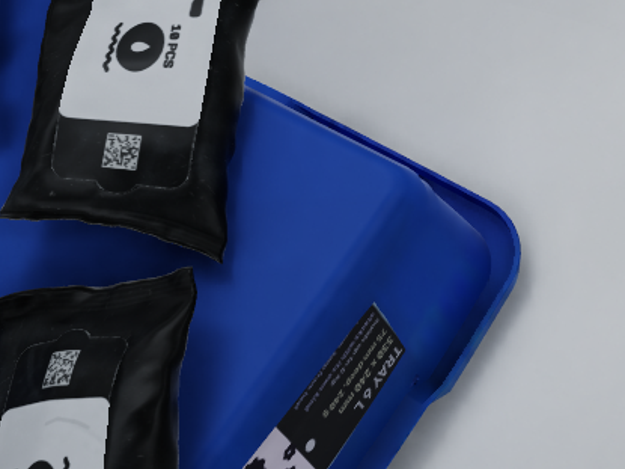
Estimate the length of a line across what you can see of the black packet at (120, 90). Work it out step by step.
True size ≈ 8.2 cm
Edge pixels: (38, 74), (240, 114)
Size in pixels = √((240 − 38)² + (114 − 74)²) = 206 px
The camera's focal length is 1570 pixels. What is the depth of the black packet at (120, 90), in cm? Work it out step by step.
Depth = focal length × true size / size in pixels = 1570 × 8.2 / 206 = 62.5 cm
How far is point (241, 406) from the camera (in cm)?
54.3
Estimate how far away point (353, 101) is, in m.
0.686
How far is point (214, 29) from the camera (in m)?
0.593
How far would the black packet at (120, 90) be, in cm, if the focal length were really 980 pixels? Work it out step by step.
Depth = focal length × true size / size in pixels = 980 × 8.2 / 206 = 39.0 cm
